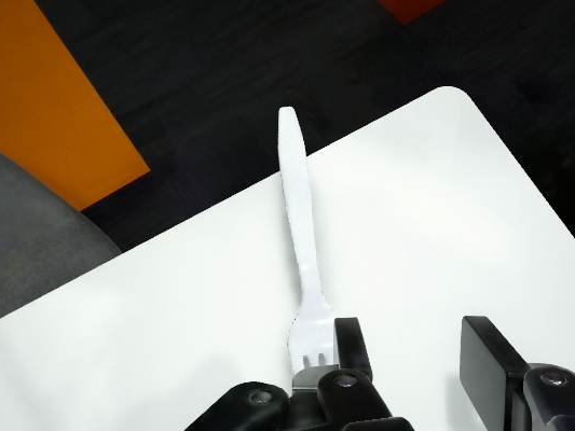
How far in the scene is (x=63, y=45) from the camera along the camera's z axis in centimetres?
117.9

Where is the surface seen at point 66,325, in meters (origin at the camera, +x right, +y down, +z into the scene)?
(-0.093, 0.046, 0.235)

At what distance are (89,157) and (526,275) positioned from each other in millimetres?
958

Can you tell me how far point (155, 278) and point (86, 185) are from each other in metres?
0.853

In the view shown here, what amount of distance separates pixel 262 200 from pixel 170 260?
0.049 m

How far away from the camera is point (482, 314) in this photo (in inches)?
9.19

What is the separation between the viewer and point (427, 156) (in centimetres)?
26.7

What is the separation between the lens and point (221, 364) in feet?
0.744

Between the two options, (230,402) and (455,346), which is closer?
(230,402)

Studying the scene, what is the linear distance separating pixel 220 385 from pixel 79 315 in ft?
0.223

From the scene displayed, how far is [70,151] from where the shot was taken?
1.066 meters

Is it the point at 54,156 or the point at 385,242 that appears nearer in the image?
the point at 385,242

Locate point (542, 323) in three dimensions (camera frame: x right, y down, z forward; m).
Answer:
(0.107, 0.046, 0.231)

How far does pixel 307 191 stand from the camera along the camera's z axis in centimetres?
25.4

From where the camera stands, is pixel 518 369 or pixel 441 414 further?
pixel 441 414

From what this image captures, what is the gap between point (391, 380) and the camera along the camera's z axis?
223 mm

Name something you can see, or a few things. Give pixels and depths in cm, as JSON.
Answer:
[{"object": "white fork", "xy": [300, 342], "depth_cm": 22.7}]

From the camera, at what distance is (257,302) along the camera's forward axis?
9.36 inches
